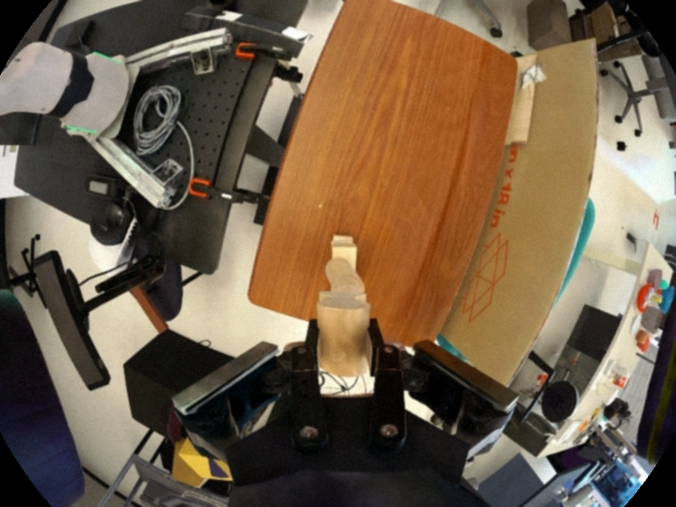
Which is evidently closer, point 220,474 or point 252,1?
point 252,1

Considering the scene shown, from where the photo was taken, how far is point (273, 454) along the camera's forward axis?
2.56 inches

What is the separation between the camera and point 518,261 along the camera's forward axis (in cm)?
33.2

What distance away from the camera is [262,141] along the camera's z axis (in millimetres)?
707

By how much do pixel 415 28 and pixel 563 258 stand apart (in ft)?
1.407

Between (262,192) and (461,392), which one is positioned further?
(262,192)

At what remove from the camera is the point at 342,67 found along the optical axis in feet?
1.120

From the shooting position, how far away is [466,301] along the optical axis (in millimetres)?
419

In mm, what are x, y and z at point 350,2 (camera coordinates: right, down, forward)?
(22, -437, 310)

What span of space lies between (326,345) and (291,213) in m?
0.272

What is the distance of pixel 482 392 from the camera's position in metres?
0.083

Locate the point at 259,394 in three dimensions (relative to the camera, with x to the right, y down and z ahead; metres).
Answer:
(-0.041, 0.073, 0.119)

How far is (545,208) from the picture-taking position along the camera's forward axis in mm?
298

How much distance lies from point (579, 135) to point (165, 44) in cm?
71.4

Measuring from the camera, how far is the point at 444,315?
1.406ft

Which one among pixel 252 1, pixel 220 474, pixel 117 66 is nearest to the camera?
pixel 117 66

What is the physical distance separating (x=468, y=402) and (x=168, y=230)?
0.534 metres
